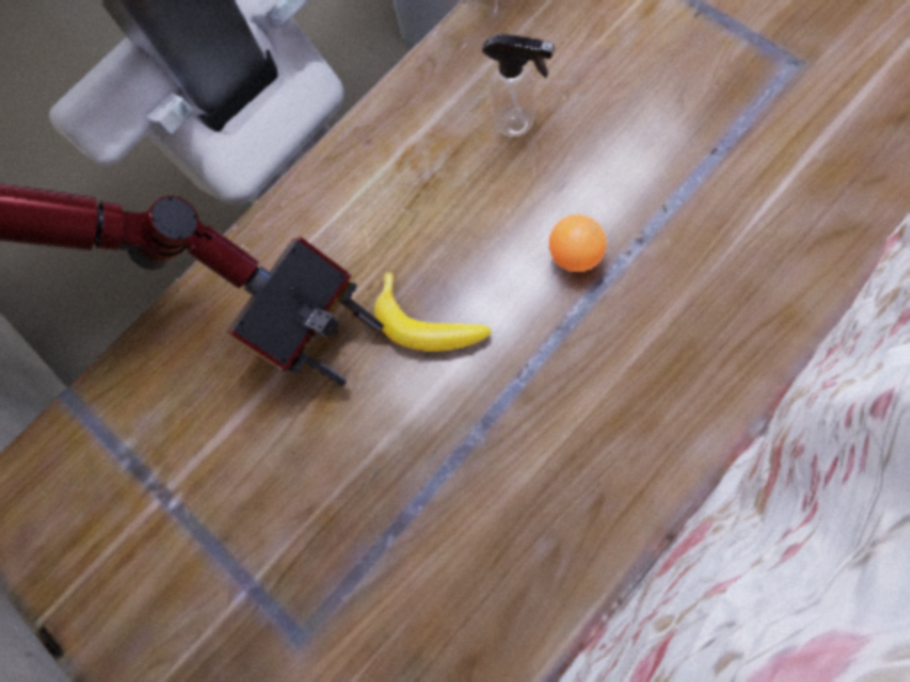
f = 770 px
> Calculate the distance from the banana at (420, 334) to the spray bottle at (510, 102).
Going straight from the banana at (420, 334) to the spray bottle at (510, 102) covers 33.5 cm.
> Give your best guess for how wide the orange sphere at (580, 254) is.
The breadth of the orange sphere at (580, 254) is about 7.2 cm.
